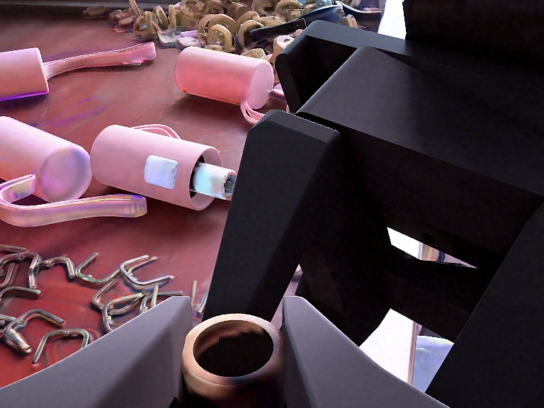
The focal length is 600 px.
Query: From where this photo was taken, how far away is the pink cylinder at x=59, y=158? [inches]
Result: About 11.3 in
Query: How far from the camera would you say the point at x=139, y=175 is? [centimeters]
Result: About 28.5 cm
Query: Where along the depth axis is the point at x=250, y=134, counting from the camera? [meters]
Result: About 0.119 m
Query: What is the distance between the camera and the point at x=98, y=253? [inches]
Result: About 10.4 in
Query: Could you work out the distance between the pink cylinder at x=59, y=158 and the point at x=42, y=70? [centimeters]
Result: About 14.3 cm
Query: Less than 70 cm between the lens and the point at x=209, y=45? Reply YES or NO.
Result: YES
